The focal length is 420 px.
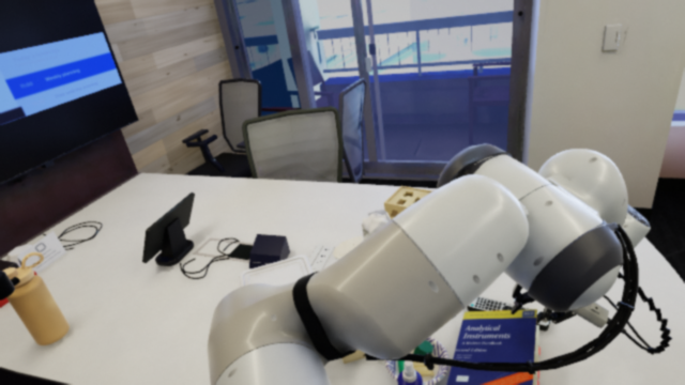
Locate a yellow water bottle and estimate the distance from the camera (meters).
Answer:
[27, 306], 1.197 meters

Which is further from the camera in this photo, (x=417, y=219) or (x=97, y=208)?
(x=97, y=208)

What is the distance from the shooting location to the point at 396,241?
38.2 cm

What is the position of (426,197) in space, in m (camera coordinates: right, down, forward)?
(0.082, 0.005, 0.411)

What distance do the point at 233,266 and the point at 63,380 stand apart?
1.863 feet

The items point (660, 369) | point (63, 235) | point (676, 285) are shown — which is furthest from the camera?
point (63, 235)

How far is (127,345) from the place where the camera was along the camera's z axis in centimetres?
122.1

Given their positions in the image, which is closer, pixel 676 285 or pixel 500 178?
pixel 500 178

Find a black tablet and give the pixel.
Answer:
(166,234)

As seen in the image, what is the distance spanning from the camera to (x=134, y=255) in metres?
1.66

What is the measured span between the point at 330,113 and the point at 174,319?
1.24 m

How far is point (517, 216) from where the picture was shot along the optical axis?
378 millimetres

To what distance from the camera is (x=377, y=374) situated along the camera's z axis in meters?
1.02

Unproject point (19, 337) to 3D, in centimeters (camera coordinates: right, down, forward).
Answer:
(-100.9, 45.3, 131.8)

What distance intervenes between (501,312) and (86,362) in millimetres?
1139

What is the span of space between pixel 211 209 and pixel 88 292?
23.54 inches

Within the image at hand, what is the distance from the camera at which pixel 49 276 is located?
5.265 ft

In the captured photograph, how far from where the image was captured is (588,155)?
0.49 metres

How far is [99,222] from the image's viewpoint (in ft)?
6.36
